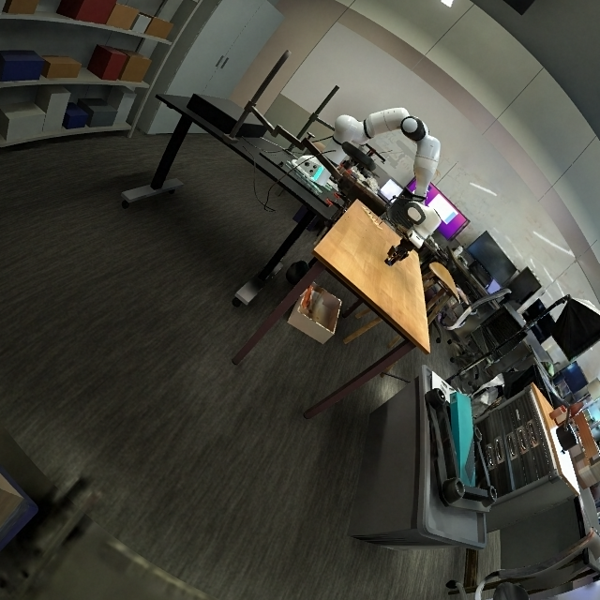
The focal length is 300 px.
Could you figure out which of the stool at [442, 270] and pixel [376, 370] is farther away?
stool at [442, 270]
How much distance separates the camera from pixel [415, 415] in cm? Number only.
141
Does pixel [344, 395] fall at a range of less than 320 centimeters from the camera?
Yes
